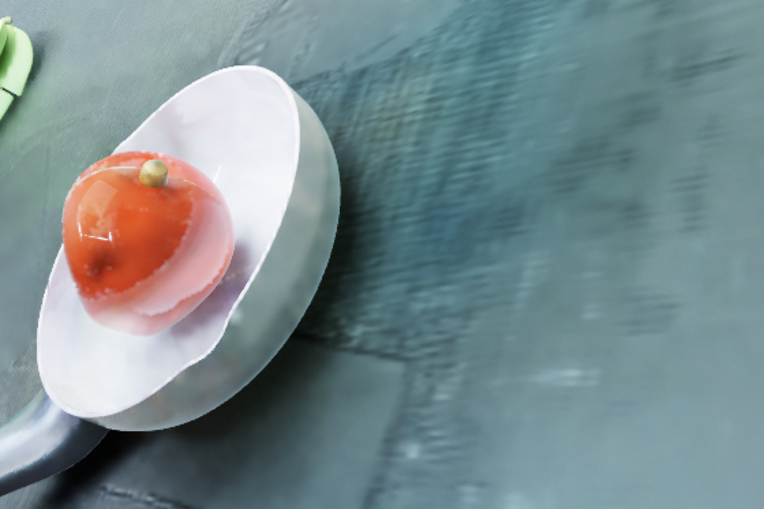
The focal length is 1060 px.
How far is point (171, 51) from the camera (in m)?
0.445
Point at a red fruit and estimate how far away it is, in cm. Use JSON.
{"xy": [128, 249], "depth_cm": 29.5}
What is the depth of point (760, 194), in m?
0.211
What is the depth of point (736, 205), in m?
0.214
